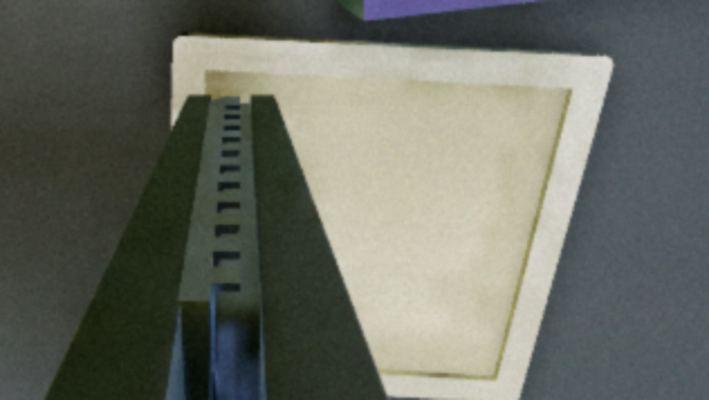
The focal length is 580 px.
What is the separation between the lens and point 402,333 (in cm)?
18.7

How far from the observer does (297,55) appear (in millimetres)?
140

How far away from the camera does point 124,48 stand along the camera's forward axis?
13.6 cm

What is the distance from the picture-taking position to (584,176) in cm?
17.7

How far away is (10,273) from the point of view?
15.8 cm

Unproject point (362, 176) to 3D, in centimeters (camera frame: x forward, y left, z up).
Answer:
(16.1, -0.1, 0.7)

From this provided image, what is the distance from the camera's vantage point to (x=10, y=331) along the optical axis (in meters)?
0.166

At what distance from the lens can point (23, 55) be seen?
0.431ft

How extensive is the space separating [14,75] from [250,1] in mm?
65

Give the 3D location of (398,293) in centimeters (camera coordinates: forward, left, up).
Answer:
(18.0, -1.1, -2.6)

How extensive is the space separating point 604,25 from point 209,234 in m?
0.142

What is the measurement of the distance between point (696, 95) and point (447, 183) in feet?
0.216

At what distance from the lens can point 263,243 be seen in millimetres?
44

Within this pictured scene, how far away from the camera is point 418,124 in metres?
0.157

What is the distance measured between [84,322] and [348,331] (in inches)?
0.63

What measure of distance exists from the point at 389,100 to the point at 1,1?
0.102 metres

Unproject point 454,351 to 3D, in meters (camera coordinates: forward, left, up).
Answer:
(0.193, -0.027, -0.045)
